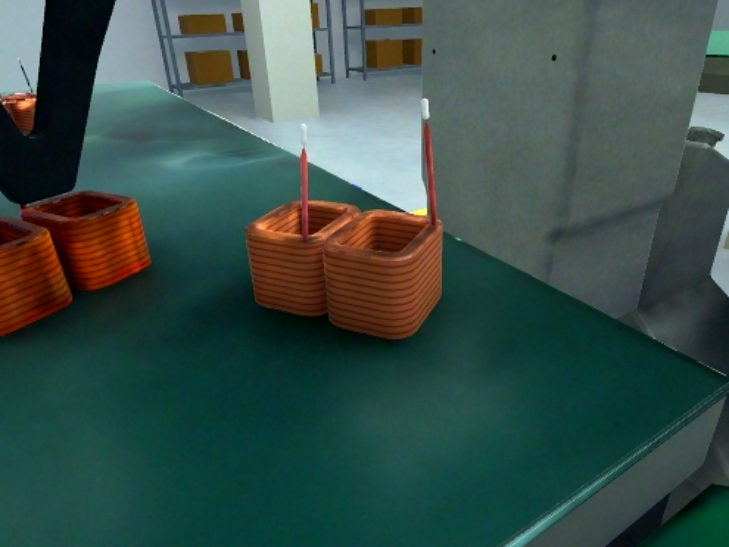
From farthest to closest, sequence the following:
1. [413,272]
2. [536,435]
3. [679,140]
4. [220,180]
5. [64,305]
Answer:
[679,140], [220,180], [64,305], [413,272], [536,435]

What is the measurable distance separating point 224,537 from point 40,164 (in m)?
0.094

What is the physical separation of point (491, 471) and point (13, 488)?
0.084 meters

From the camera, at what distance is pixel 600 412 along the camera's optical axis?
0.101 meters

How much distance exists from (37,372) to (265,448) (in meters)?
0.064

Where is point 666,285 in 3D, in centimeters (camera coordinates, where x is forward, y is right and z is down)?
(61.0, 36.7, 1.4)

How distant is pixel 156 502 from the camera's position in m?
0.088

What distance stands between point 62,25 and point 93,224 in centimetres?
5.6

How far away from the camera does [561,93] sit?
13.86 inches

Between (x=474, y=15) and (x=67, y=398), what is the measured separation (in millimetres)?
401

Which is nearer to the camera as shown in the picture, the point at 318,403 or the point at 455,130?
the point at 318,403

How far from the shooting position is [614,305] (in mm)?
489

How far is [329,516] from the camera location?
83mm

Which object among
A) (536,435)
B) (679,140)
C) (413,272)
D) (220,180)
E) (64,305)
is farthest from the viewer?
(679,140)

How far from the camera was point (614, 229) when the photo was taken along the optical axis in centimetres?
44.0

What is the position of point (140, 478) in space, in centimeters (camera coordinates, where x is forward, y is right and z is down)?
(9.2, -4.0, 3.7)

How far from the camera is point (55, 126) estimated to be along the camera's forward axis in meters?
0.120

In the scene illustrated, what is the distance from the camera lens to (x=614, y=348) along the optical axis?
119 millimetres

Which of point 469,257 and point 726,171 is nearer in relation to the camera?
point 469,257

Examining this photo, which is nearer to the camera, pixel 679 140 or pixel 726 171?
pixel 679 140

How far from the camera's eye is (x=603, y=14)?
0.324 metres

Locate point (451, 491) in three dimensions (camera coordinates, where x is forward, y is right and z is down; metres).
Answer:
(0.086, 0.015, 0.037)

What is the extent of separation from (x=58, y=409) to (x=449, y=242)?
12.4cm
